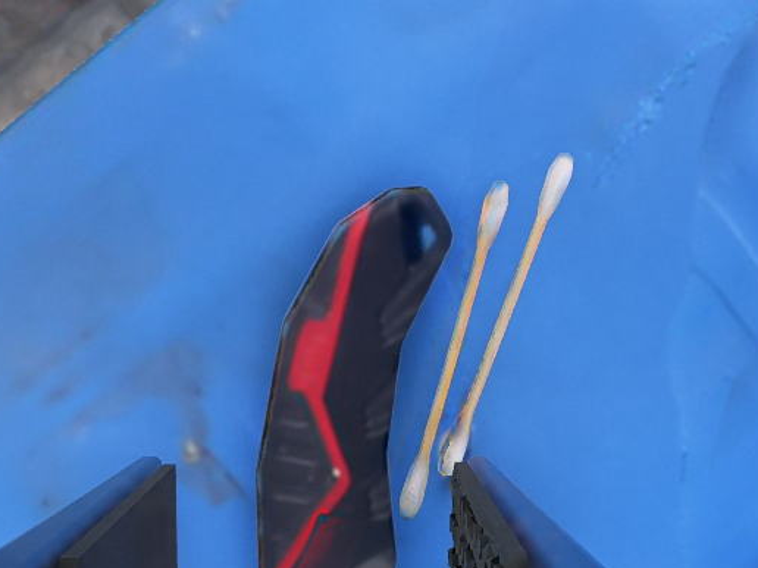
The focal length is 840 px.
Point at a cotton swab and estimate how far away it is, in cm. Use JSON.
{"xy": [419, 482], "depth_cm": 17.3}
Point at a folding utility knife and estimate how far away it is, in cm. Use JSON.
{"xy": [370, 256], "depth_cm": 15.0}
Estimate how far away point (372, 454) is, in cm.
15.4
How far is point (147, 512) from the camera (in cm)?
11.8
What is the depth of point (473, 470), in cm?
13.0
